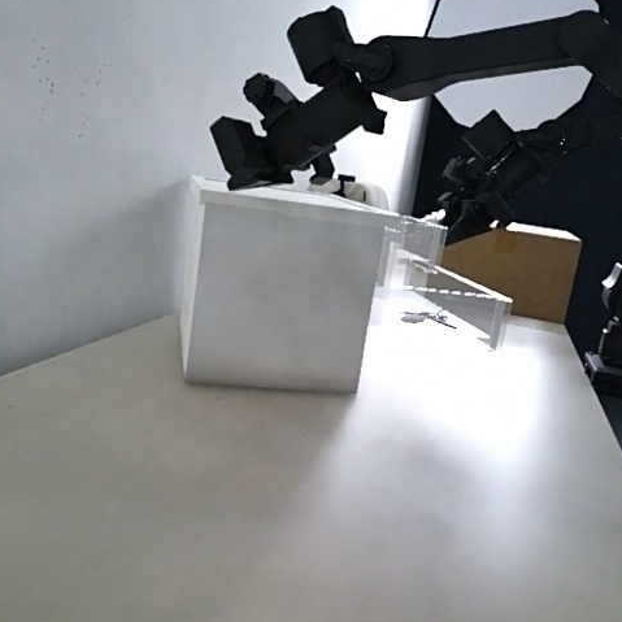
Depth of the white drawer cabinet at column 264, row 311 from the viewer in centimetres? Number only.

81.3

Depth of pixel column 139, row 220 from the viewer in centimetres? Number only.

96.9

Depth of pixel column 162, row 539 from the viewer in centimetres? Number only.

48.8

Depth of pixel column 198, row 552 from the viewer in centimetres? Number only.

47.9

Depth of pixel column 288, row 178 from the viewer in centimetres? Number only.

79.8

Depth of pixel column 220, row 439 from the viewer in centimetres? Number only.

66.9

